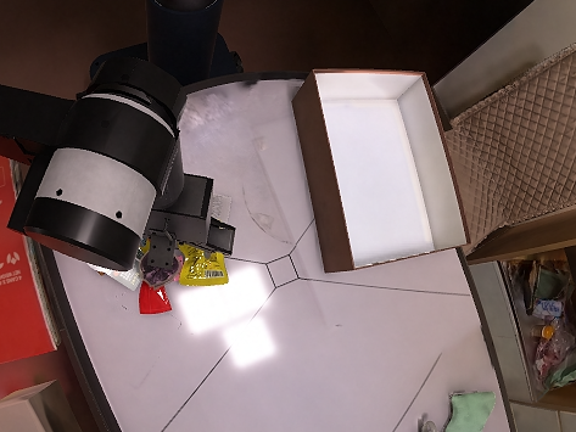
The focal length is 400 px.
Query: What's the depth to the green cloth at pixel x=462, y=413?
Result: 27.7 inches
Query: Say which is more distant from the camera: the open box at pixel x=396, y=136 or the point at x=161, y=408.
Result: The open box at pixel x=396, y=136
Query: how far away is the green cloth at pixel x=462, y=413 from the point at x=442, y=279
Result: 11.3 inches
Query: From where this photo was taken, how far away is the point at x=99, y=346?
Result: 22.9 inches
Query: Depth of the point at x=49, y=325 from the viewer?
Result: 24.9 inches
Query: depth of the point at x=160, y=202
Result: 12.1 inches
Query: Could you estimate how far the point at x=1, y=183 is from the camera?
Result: 25.4 inches
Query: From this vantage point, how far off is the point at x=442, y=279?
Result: 30.6 inches
